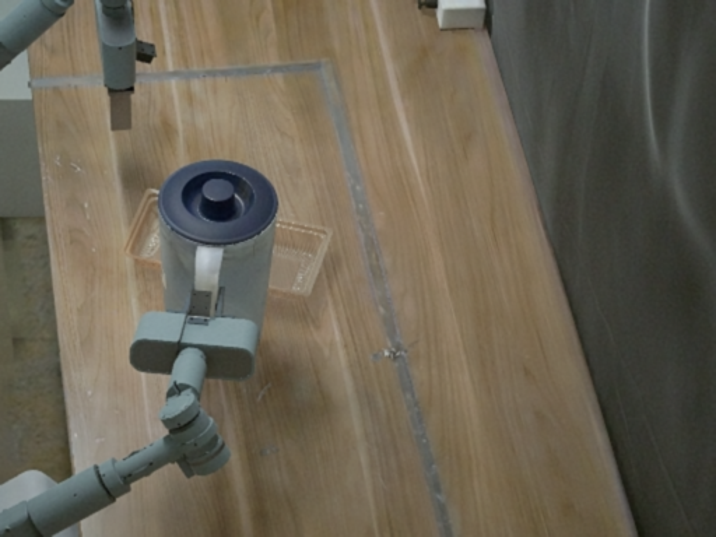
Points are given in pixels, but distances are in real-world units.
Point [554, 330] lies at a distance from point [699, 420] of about 0.5 m.
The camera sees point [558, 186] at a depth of 3.7 m.
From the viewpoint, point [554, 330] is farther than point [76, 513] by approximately 0.5 m.
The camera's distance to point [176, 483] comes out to 3.4 m.
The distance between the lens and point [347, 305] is 3.7 m.
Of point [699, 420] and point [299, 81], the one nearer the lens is point [699, 420].
